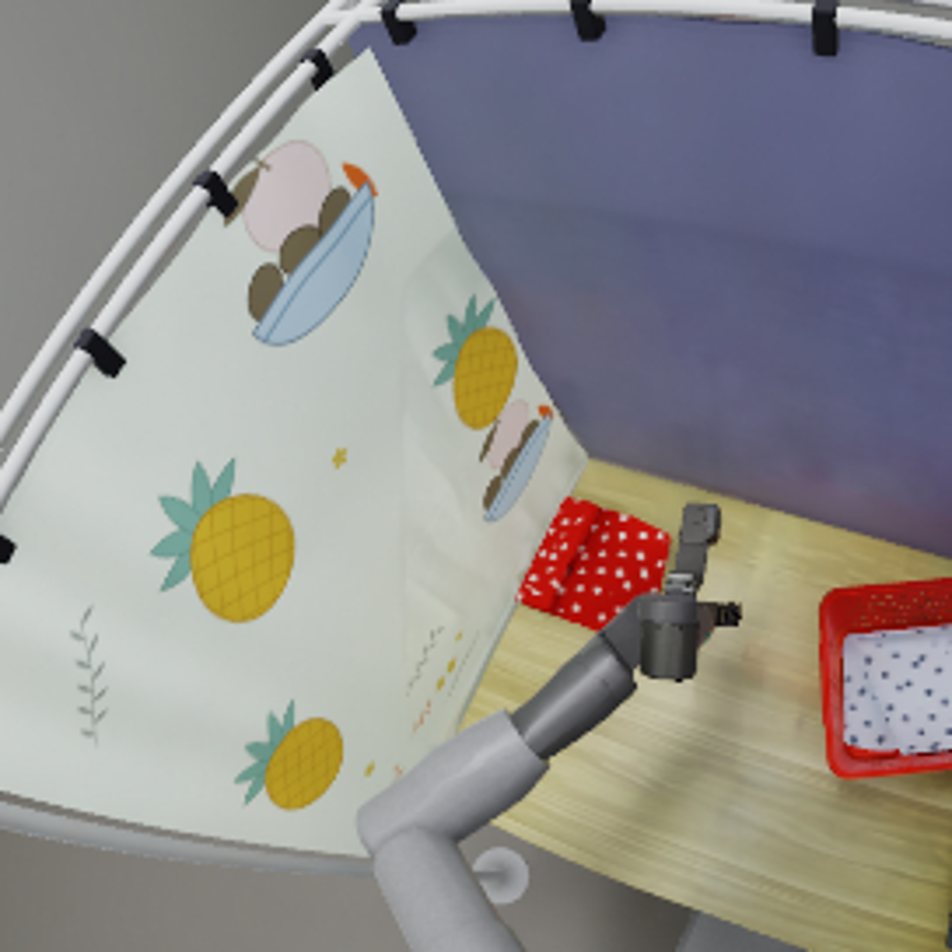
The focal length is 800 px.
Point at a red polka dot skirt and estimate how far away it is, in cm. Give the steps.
Pixel: (568, 579)
Endpoints: (574, 622), (625, 514)
Size in pixels = √((625 − 574)² + (622 − 514)²) = 119 px
Real size ≈ 18.7 cm
Depth = focal length × real size ÷ size in pixels = 800 × 18.7 ÷ 119 = 125.7 cm
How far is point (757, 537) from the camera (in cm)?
118.8
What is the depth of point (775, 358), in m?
0.874
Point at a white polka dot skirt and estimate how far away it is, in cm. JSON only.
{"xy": [925, 677], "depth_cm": 98.9}
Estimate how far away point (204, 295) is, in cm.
58.4
